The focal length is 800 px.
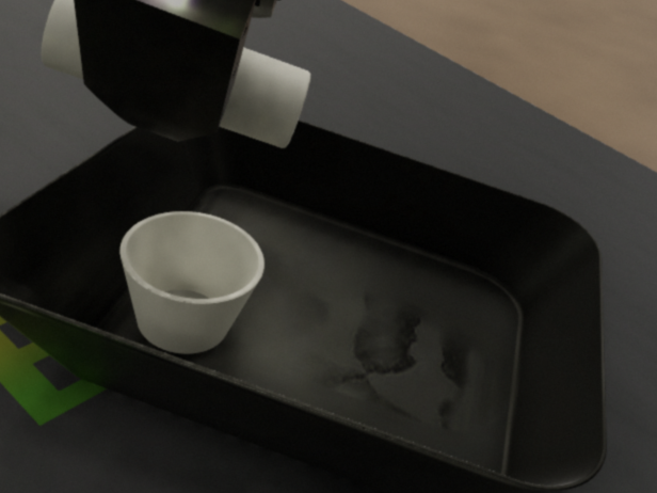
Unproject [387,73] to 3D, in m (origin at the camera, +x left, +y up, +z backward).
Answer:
(-0.028, 0.083, -0.384)

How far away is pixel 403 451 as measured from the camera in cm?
16.9

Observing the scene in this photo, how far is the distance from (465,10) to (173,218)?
0.327 meters

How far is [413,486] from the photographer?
18.2cm

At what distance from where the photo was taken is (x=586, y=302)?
22.7 centimetres

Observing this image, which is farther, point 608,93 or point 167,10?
point 608,93

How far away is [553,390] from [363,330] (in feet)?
0.183

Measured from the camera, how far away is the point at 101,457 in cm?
18.4

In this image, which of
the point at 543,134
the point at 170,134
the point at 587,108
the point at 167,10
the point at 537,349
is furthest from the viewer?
the point at 587,108

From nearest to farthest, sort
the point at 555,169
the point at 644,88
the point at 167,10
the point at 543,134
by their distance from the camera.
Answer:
the point at 167,10
the point at 555,169
the point at 543,134
the point at 644,88

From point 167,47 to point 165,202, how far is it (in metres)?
0.107

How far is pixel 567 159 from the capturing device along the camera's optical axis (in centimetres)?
35.6

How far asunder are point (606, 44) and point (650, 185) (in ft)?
0.573

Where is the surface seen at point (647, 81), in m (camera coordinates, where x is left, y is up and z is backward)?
(-0.184, 0.095, -0.461)

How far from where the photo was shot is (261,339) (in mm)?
222

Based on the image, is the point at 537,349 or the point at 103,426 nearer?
the point at 103,426

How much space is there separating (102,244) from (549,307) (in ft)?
0.435

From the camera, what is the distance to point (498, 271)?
267 mm

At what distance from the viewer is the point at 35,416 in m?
0.189

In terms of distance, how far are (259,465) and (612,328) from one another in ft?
0.445

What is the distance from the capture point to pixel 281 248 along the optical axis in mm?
256

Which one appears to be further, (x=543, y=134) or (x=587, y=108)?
(x=587, y=108)

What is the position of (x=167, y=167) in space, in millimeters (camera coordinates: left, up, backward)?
(50, 25, -251)
